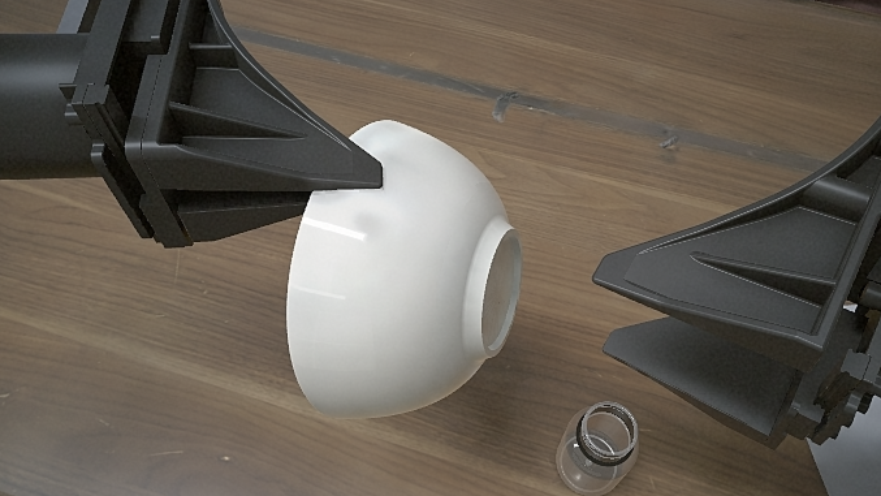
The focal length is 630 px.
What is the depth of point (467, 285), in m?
0.255
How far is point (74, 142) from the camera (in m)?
0.237
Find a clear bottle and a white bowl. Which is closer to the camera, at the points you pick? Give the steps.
Clear bottle: at (588, 466), depth ≈ 38.8 cm
White bowl: at (450, 293), depth ≈ 24.8 cm
Depths: 24.8 < 38.8
Closer to the camera: white bowl
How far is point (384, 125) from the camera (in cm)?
27.6
